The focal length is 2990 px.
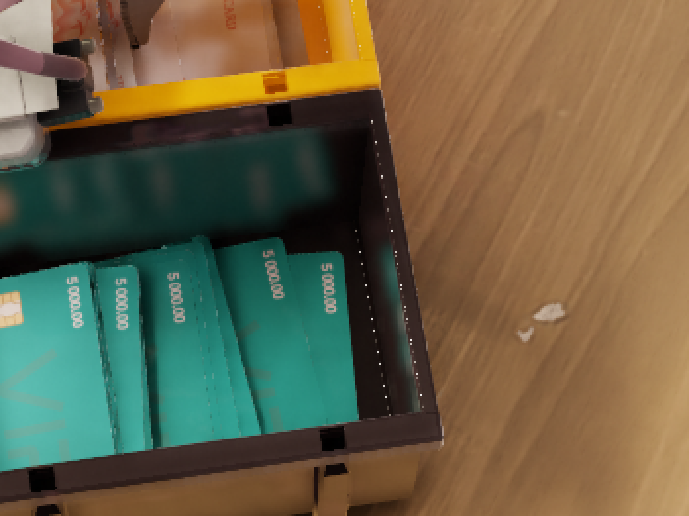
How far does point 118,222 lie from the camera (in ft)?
3.234

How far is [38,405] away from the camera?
973 mm

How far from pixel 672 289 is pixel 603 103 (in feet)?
0.241

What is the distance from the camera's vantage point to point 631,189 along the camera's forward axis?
1026 mm

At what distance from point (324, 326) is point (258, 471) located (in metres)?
0.103

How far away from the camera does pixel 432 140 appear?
103.2 centimetres

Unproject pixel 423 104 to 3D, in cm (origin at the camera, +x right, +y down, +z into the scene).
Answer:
(2.7, -5.3, 103.7)

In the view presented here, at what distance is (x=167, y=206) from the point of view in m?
0.981

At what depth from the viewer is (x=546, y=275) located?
39.84 inches

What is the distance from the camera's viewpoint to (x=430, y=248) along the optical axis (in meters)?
1.015

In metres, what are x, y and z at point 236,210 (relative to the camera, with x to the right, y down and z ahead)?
(-0.036, -0.016, 0.991)

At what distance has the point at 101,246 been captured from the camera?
1.000m

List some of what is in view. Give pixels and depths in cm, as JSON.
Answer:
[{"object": "green credit card", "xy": [122, 295], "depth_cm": 98.8}, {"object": "black bin", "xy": [97, 181], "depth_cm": 95.7}]
